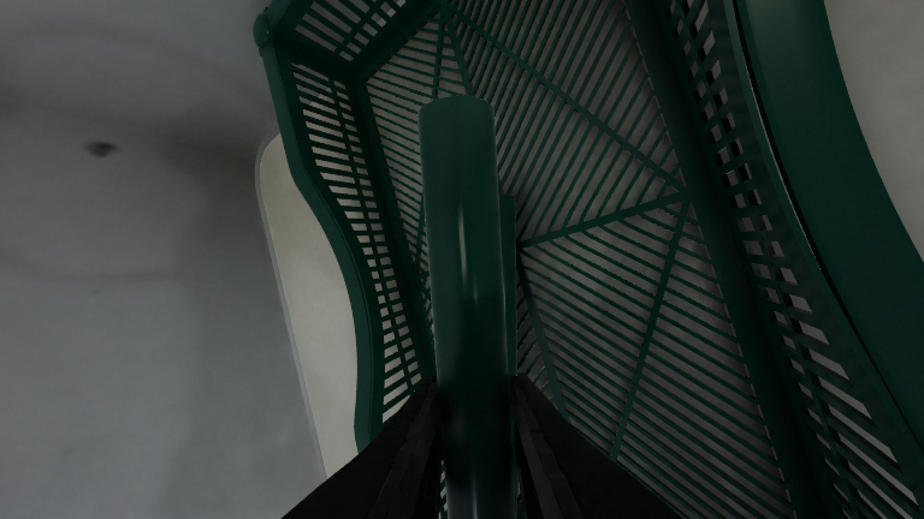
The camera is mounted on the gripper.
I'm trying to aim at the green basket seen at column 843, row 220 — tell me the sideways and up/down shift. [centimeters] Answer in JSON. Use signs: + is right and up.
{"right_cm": 10.3, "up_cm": 5.5}
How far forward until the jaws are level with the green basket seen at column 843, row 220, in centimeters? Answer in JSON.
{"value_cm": 1.1}
